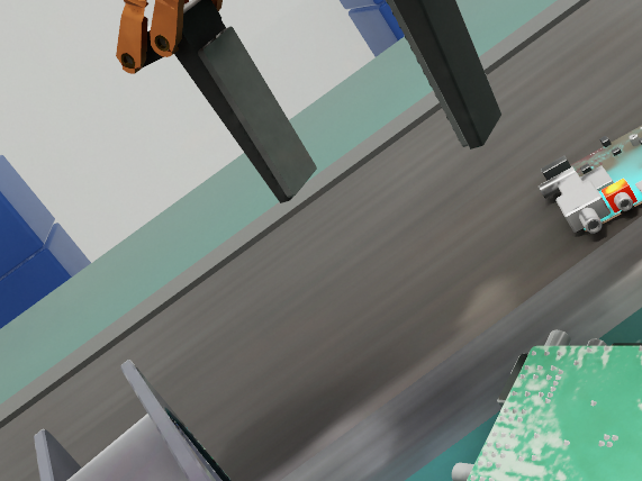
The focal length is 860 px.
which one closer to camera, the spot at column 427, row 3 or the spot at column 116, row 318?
the spot at column 427, row 3
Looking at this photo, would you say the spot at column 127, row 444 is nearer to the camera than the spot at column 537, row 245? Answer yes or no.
yes
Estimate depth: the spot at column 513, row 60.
around 32.9 inches
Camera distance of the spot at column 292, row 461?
around 17.7 inches
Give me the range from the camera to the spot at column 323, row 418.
around 18.4 inches
